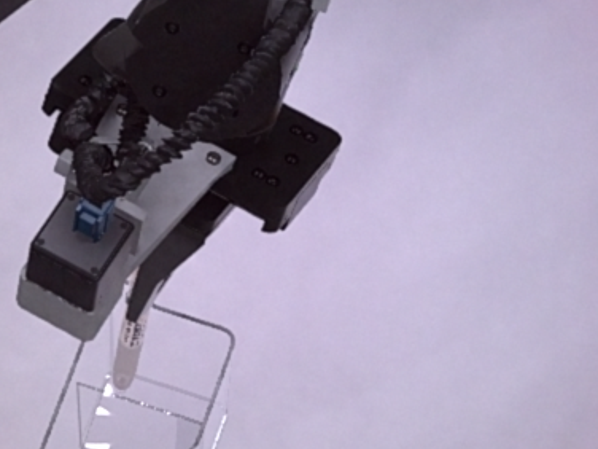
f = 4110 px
Query: Range to the point at <283, 23>, in metres?
Result: 1.40 meters or so.
Query: Say the depth of the point at <89, 290>. Answer in metres.
Result: I'd say 1.47 meters.
Query: Where along the depth axis is the point at <169, 187>, counting from the camera, in metres?
Result: Somewhere near 1.52 meters.
